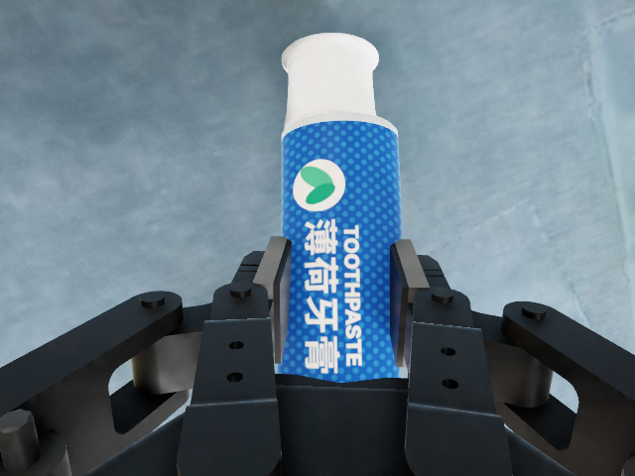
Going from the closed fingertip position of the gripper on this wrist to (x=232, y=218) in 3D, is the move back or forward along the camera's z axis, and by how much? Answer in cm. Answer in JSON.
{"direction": "forward", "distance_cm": 8.0}

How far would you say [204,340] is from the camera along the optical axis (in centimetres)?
8.8

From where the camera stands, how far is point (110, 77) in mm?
203

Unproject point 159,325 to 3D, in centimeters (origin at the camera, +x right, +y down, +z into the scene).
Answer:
(-3.2, 1.8, 10.6)

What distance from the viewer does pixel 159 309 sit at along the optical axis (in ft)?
0.36

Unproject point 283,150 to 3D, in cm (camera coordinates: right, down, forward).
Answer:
(-1.1, -2.7, 16.2)

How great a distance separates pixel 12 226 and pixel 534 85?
23.2 centimetres

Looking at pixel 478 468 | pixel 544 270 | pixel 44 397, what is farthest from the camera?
pixel 544 270

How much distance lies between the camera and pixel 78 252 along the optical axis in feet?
0.79

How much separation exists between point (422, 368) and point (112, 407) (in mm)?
67

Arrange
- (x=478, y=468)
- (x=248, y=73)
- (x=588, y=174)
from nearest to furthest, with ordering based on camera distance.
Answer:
(x=478, y=468) → (x=248, y=73) → (x=588, y=174)

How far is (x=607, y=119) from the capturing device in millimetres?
221

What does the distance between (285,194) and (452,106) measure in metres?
0.10

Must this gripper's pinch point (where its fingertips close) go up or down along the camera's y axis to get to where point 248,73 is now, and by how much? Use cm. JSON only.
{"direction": "up", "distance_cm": 7.6}

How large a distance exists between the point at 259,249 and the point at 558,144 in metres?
0.14

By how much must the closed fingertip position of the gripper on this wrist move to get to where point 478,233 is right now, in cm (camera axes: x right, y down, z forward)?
(6.9, -1.3, 9.0)

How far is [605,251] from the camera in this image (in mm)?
254

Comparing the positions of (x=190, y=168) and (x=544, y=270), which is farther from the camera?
(x=544, y=270)

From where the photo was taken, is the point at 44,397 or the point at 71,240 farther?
the point at 71,240

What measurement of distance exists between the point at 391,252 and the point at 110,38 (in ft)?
0.45

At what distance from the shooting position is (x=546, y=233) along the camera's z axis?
0.25 meters

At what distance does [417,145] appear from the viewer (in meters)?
0.22

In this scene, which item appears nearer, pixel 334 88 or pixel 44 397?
pixel 44 397

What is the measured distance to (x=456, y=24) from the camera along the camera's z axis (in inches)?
7.86

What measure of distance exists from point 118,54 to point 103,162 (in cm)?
4.6

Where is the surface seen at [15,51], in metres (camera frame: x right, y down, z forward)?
(-0.114, -0.071, 0.197)

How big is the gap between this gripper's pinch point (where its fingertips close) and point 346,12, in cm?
10.4
